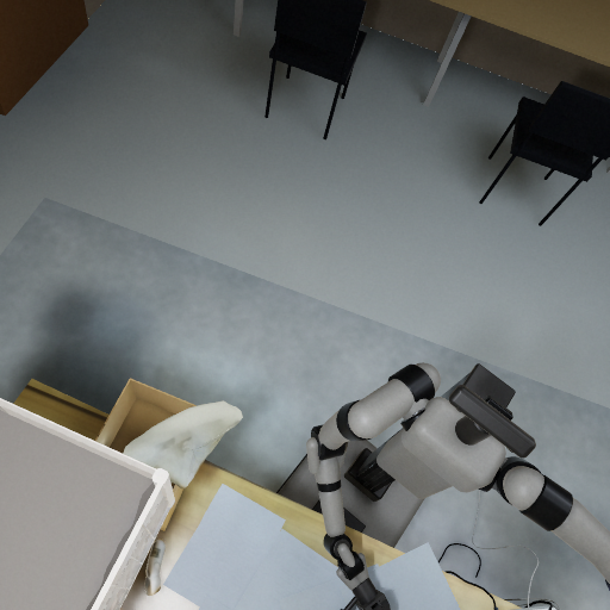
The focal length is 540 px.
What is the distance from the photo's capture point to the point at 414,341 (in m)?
2.718

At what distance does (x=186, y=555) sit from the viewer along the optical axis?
57.60 inches

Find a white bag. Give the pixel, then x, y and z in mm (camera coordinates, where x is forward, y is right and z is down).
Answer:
[163, 449], at (1426, -374, 383)

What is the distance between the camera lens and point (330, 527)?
1411mm

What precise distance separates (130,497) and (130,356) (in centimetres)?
151.9

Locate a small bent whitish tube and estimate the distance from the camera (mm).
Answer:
[153, 578], 1383 mm

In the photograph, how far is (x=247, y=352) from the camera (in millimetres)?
2536

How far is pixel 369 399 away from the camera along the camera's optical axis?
3.829 feet

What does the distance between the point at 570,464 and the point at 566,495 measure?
68.34 inches

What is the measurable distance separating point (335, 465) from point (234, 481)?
0.344m

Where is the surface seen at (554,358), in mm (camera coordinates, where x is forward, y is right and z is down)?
(2816, 1305, 277)

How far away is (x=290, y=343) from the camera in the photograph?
2595 mm

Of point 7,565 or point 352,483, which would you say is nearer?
point 7,565

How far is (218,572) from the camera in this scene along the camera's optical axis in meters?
1.457

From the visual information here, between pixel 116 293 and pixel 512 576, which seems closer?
pixel 512 576

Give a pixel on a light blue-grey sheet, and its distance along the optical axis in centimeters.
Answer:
(297, 576), 148.6 centimeters

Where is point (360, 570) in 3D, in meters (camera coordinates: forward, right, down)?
(1.395, 0.143, 0.686)

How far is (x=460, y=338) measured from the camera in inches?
109.16

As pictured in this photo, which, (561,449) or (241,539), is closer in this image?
(241,539)

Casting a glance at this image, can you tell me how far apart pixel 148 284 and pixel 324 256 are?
3.004 feet
